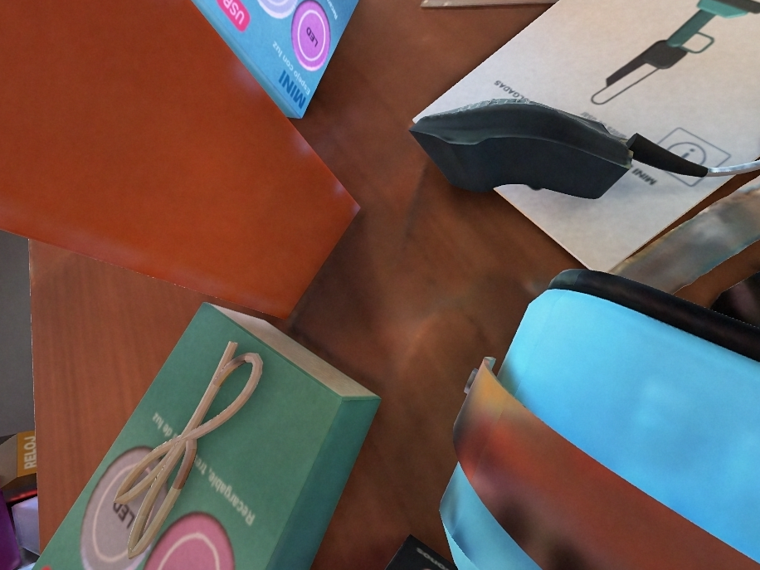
Any idea how wide the dark grey charger adapter is?
Options: 0.6 cm | 1.2 cm | 2.1 cm | 3.9 cm
Answer: 3.9 cm
Length of the dark grey charger adapter?
Options: 5.9 cm | 8.7 cm
Answer: 8.7 cm
depth of the beige cord
Options: 19.7 cm | 12.5 cm | 8.0 cm
Answer: 12.5 cm
Camera-to-black cable range?
Options: 22.0 cm | 8.9 cm | 14.0 cm | 34.7 cm
Answer: 14.0 cm
